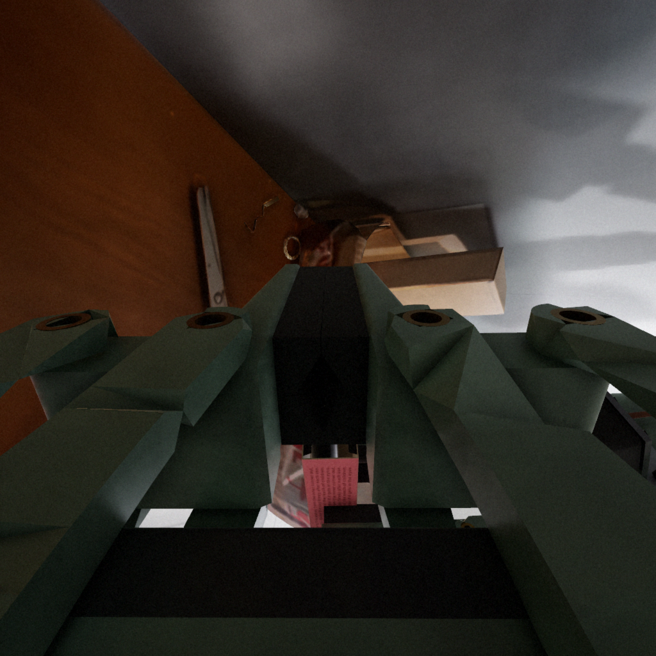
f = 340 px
depth at the spot at pixel x=48, y=291: 7.4 inches
the spot at pixel x=631, y=452 → the spot at pixel x=220, y=305 length: 10.1 inches
the spot at pixel x=11, y=86 range from camera: 6.5 inches
Euclidean the spot at pixel x=48, y=291–the spot at pixel x=492, y=291: 12.5 inches
nearer of the spot at pixel x=647, y=450 and the spot at pixel x=492, y=291: The spot at pixel x=647, y=450
the spot at pixel x=341, y=249 depth: 12.2 inches
the spot at pixel x=631, y=452 range from camera: 4.9 inches
